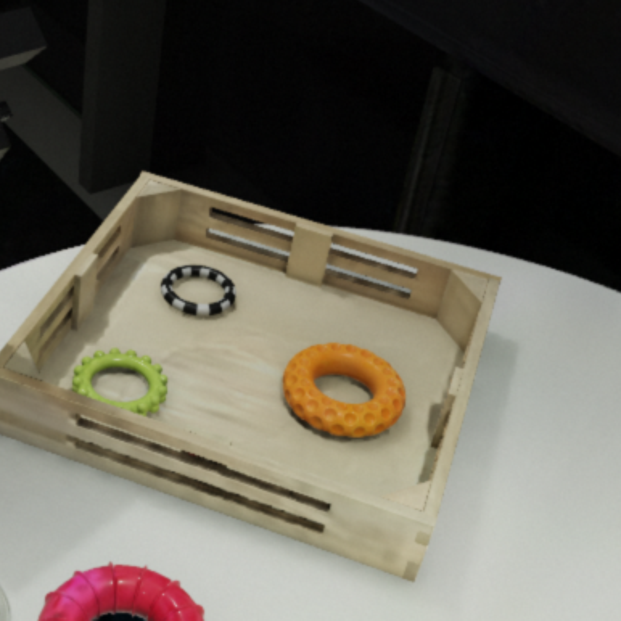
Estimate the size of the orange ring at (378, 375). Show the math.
Real span ≈ 8.8 cm
Edges: (283, 390), (405, 390)
Span in pixels = 405 - 283 = 122 px
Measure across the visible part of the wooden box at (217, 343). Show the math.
Real span ≈ 30.1 cm
Edges: (53, 285), (459, 430)
Span in pixels = sqrt((459 - 53)^2 + (430 - 285)^2) = 431 px
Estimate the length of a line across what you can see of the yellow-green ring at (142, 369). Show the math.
Real span ≈ 6.6 cm
Edges: (82, 363), (166, 393)
Span in pixels = sqrt((166 - 82)^2 + (393 - 363)^2) = 89 px
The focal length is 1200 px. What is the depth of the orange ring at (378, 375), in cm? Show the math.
Depth = focal length * real span / span in pixels = 1200 * 8.8 / 122 = 86.6 cm
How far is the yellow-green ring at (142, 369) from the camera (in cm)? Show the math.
Depth = focal length * real span / span in pixels = 1200 * 6.6 / 89 = 89.0 cm
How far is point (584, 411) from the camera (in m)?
0.900
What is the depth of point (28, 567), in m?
0.731
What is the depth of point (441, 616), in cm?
73.3
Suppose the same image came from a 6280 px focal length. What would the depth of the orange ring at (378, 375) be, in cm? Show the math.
Depth = focal length * real span / span in pixels = 6280 * 8.8 / 122 = 453.0 cm
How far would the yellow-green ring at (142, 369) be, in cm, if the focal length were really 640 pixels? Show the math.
Depth = focal length * real span / span in pixels = 640 * 6.6 / 89 = 47.5 cm
